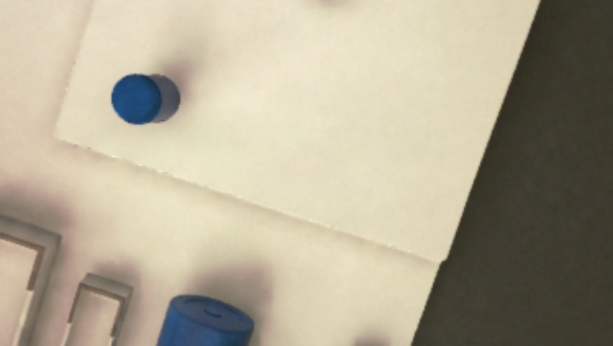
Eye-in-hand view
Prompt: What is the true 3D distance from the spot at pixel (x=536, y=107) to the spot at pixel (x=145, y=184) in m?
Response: 0.16

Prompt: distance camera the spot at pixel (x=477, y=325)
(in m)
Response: 0.29

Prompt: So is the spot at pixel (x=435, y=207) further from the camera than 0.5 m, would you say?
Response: No

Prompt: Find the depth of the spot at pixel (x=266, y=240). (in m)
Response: 0.28

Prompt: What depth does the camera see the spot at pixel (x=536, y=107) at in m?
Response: 0.28

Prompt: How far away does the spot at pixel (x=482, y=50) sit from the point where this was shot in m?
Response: 0.26

